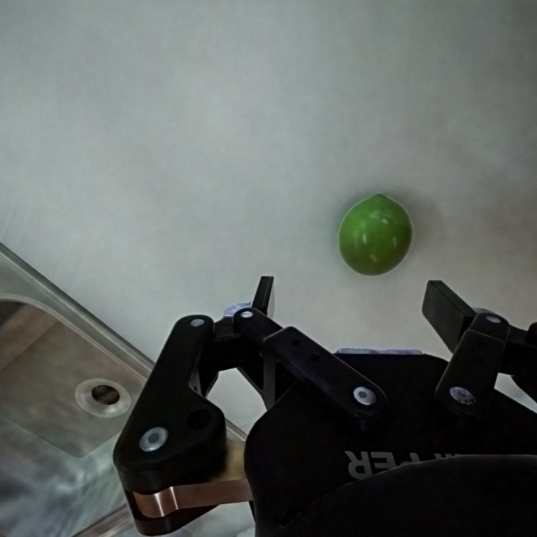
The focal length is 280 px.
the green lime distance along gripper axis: 42 millimeters
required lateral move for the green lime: Right
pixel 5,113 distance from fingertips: 278 millimeters
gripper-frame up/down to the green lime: 26 millimeters up
